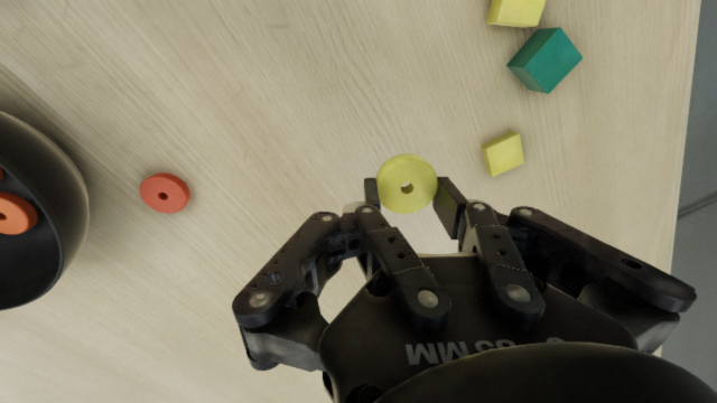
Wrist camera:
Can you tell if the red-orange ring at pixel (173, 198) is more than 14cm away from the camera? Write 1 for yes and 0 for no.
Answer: 1
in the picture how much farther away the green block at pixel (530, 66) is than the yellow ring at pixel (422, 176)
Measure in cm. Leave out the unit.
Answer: 4.4
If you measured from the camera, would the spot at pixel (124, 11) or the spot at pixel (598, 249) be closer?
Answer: spot at pixel (598, 249)
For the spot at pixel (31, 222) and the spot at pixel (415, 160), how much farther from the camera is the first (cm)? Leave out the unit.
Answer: 8.3
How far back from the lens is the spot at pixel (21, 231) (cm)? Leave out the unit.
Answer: 23.5
